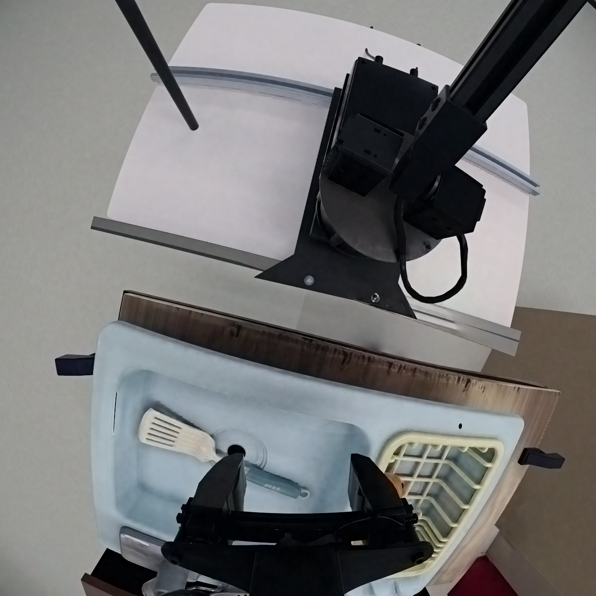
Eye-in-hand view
jaw tips to the yellow dish rack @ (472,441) forward along the gripper's pointing direction: 6 cm
closest to fingertips between point (309,423) and the spatula @ (196,440): point (309,423)
the yellow dish rack left-right relation to gripper: right
point (453,483) ahead of fingertips along the tool axis: 11 cm
remaining stroke from the gripper tips to point (156,551): 5 cm
Hand cam up/down from the gripper axis for point (156,551): down
